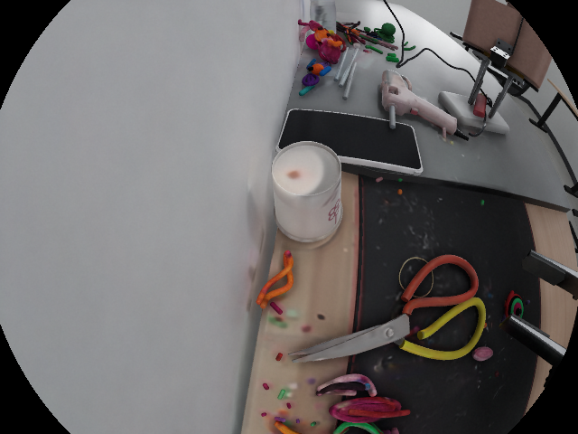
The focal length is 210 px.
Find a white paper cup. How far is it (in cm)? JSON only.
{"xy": [313, 167], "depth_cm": 15.3}
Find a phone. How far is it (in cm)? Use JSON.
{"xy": [380, 145], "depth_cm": 21.0}
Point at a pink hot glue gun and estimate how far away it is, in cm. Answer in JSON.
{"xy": [404, 96], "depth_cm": 22.1}
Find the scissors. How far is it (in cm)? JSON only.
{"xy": [397, 328], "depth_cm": 14.5}
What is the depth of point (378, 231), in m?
0.193
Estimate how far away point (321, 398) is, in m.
0.136
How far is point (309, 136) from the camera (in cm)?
22.3
